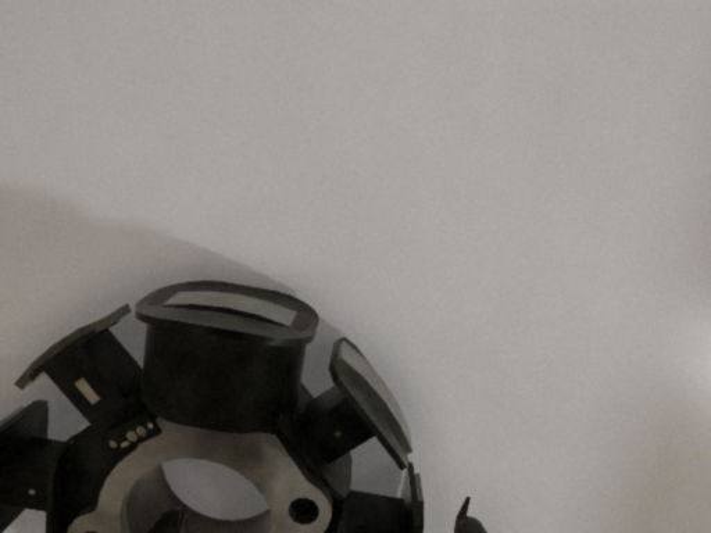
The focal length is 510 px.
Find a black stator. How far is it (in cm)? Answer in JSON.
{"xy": [229, 369], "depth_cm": 8.4}
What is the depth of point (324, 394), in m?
0.10
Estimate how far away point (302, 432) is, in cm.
9.4
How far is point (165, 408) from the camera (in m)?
0.09
